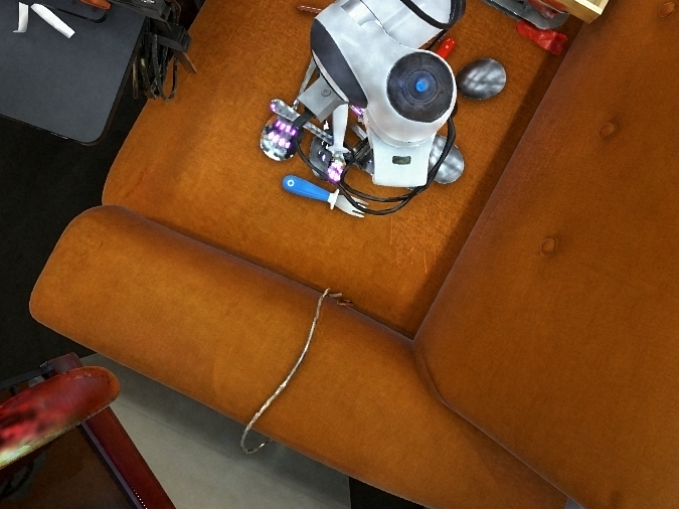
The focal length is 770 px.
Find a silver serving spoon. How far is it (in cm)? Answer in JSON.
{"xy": [486, 86], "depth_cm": 120.8}
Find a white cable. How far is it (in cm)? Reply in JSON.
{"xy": [248, 427], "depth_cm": 101.0}
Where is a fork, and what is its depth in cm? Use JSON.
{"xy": [317, 192], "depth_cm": 117.6}
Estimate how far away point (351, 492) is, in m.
1.560
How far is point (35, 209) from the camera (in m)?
1.640
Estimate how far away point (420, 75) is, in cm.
76.4
